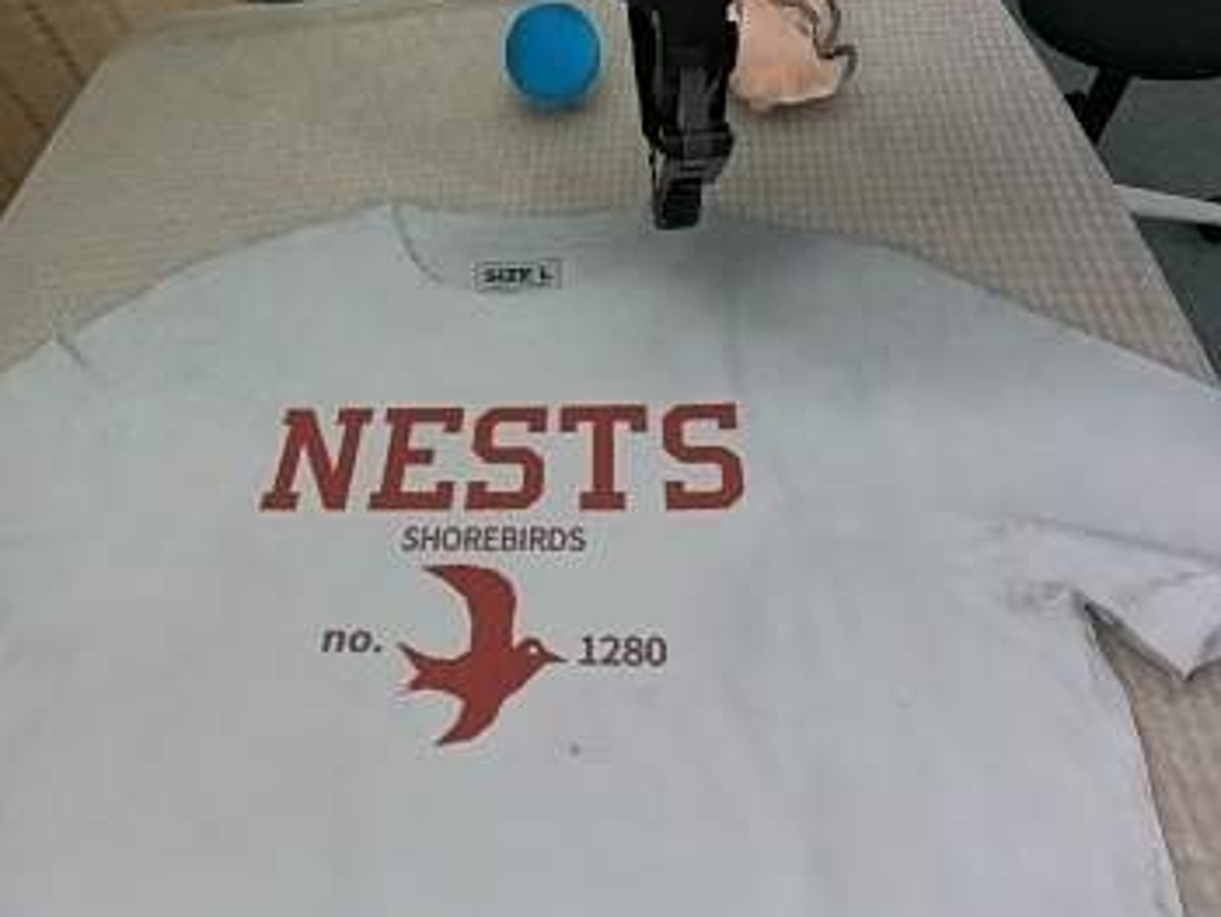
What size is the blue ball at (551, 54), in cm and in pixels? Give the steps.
Real span ≈ 6.1 cm
Edges: (505, 54), (600, 54)
Span in the image = 600 - 505 = 95 px
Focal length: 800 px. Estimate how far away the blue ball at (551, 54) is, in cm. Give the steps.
Distance = focal length · real span / span in the image = 800 · 6.1 / 95 = 51.4 cm
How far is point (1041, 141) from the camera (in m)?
0.486
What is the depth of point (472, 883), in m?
0.291
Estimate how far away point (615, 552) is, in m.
0.359
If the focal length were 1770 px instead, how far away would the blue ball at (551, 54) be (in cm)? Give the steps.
Distance = focal length · real span / span in the image = 1770 · 6.1 / 95 = 113.7 cm
